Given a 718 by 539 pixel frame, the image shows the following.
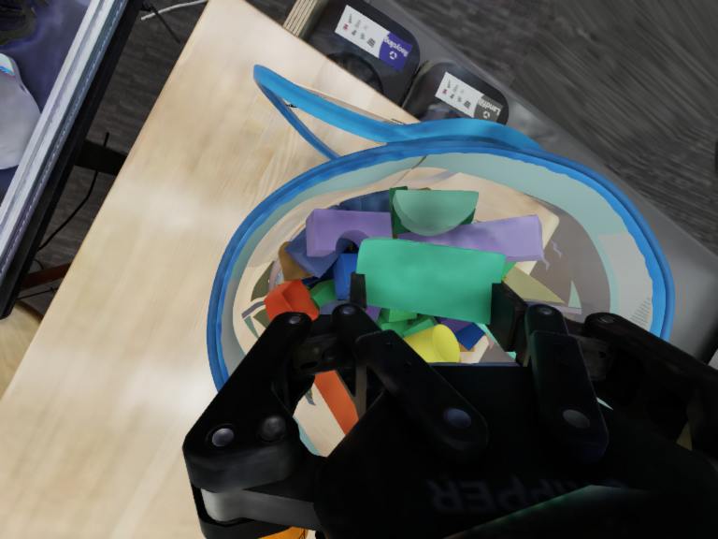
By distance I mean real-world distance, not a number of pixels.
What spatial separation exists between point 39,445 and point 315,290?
1.491ft

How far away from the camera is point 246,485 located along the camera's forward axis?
6.5 centimetres

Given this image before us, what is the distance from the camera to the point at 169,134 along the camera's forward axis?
0.423 metres

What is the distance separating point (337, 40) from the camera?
0.862 m

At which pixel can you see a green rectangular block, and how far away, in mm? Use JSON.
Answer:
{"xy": [403, 288], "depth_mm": 151}

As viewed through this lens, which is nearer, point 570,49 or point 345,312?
point 345,312

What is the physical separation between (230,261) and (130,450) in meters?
0.457

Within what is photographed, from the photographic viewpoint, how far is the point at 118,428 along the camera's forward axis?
46.0cm

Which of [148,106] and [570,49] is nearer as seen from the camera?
[148,106]

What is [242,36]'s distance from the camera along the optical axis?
16.62 inches

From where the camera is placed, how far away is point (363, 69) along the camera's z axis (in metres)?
0.914

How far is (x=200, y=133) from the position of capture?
0.429 meters

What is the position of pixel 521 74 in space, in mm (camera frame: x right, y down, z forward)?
(746, -897, 1487)

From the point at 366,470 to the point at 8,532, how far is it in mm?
710

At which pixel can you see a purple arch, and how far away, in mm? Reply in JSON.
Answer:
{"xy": [324, 230], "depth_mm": 276}

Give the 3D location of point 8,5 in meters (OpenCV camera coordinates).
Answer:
(-0.479, -0.362, 0.443)

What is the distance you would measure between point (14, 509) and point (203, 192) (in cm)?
51.5

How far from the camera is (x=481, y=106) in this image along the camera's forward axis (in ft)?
3.104

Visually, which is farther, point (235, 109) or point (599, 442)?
point (235, 109)

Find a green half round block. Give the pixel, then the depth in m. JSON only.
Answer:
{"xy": [423, 207], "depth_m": 0.291}
